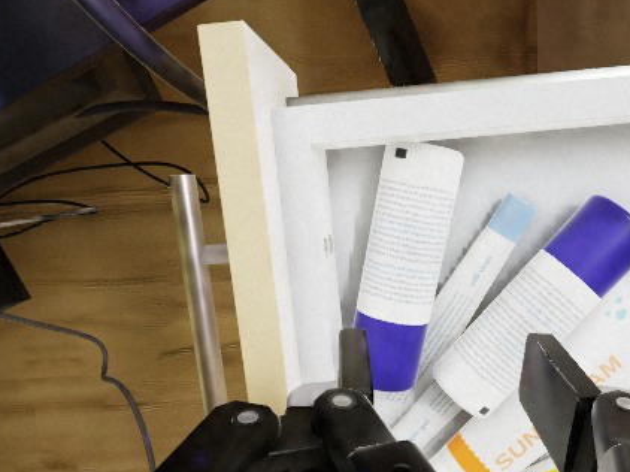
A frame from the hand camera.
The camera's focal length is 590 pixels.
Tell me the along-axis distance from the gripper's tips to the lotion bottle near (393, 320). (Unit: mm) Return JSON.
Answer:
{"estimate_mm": 107}
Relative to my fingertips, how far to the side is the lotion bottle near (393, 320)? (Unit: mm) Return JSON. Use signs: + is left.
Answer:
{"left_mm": 4}
